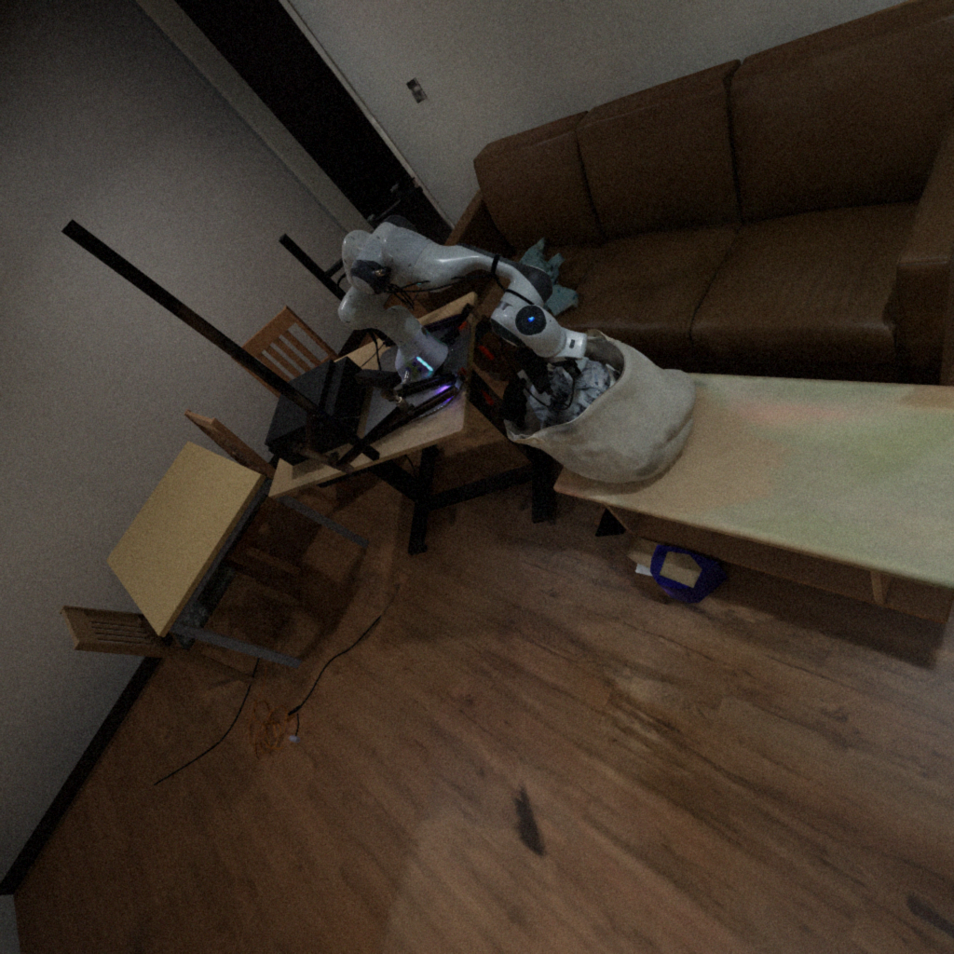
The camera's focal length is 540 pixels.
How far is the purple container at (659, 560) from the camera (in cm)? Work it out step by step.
True size ~ 16.1 cm
Edges: (666, 592), (682, 548)
Size in pixels = sqrt((682 - 666)**2 + (592 - 548)**2) = 47 px
Depth = focal length * true size / size in pixels = 540 * 16.1 / 47 = 185.0 cm
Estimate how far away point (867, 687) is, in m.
1.46
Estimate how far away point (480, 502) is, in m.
2.61
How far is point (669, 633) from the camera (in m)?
1.81
